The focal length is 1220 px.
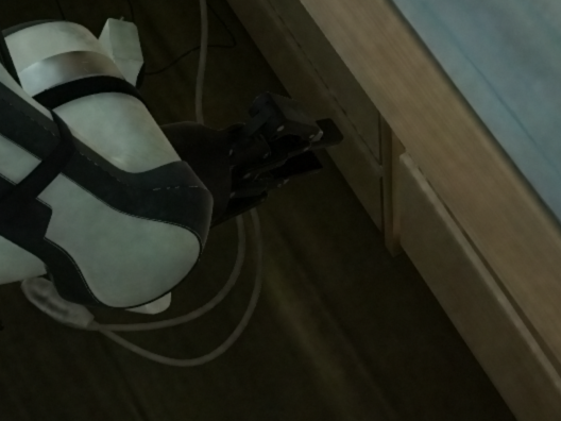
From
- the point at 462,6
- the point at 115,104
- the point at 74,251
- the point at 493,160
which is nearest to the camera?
the point at 462,6

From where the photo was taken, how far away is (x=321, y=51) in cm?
121.5

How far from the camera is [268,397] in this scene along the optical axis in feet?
4.66

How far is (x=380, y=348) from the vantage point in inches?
56.27

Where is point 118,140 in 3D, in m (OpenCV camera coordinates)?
(-0.088, -0.038, 0.666)

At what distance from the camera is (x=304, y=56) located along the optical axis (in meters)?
1.34

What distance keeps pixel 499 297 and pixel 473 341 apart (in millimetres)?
219

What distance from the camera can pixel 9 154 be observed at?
564 millimetres

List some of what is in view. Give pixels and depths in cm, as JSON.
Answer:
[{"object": "white power cable", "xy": [72, 315], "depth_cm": 145.2}]

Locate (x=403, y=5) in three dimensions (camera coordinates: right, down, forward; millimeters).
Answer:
(52, -87, 520)

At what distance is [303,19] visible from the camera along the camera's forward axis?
1.21 m

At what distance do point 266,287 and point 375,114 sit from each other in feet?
1.26

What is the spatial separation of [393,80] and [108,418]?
92.9 centimetres

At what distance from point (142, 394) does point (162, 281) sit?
0.78 m

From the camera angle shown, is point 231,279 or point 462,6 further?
point 231,279

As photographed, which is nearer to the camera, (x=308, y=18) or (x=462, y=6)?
(x=462, y=6)

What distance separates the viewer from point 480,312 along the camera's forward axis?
1187mm

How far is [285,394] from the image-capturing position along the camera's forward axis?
4.654ft
